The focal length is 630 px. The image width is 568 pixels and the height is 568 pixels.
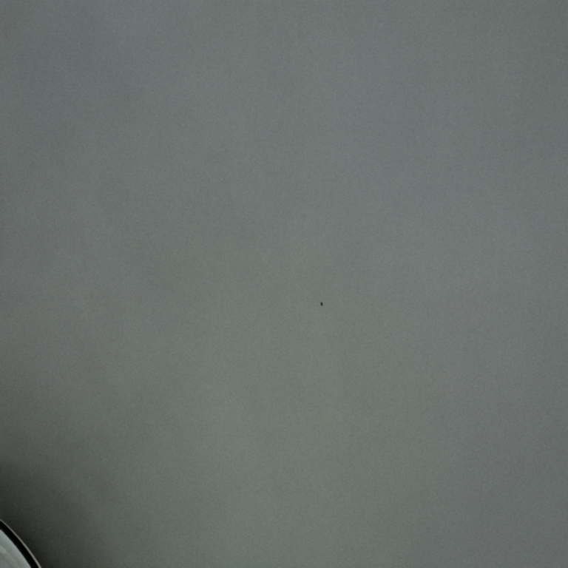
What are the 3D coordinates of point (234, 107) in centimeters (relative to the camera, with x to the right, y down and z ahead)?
(-2.5, -9.0, 32.4)

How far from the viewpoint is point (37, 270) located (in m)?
0.339

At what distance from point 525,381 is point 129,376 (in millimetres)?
190

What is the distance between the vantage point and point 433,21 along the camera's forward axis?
30.5 cm

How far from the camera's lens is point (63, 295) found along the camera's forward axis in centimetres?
33.4

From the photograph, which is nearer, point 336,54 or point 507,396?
point 507,396

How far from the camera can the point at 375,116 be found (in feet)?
1.007

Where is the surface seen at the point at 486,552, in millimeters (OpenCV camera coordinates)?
(88, 117, 276)

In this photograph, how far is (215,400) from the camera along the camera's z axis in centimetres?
31.0

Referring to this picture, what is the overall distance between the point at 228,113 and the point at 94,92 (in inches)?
3.09

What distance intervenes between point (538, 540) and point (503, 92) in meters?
0.201

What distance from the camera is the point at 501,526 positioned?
0.276 m

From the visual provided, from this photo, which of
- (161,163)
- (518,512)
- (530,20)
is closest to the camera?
(518,512)

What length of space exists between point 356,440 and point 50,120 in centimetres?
23.5

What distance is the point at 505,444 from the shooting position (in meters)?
0.279

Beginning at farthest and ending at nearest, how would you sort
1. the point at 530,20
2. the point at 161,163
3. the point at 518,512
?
the point at 161,163
the point at 530,20
the point at 518,512

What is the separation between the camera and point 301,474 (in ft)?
0.976

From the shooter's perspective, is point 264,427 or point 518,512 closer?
point 518,512

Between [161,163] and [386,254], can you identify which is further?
[161,163]

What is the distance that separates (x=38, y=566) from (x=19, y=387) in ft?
0.300

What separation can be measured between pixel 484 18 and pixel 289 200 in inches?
4.96

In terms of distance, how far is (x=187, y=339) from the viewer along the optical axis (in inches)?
12.46

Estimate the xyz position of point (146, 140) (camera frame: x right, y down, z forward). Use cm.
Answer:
(-7.3, -7.6, 33.3)
